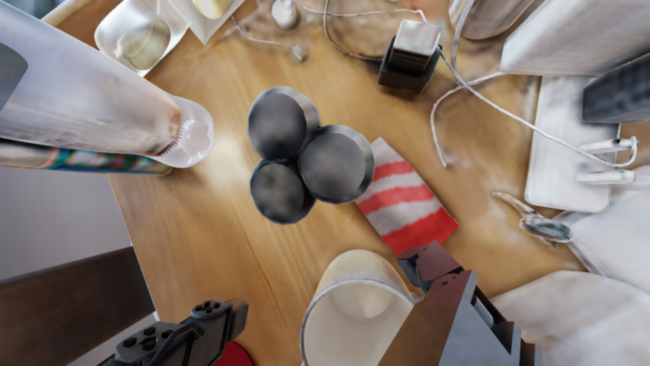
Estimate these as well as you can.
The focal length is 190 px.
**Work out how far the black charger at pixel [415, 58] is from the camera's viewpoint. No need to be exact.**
The black charger at pixel [415, 58] sits about 0.16m away.

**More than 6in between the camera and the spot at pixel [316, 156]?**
No.

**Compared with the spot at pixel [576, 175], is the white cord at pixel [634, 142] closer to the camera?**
Yes.

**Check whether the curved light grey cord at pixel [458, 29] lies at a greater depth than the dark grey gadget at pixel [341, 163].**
Yes.

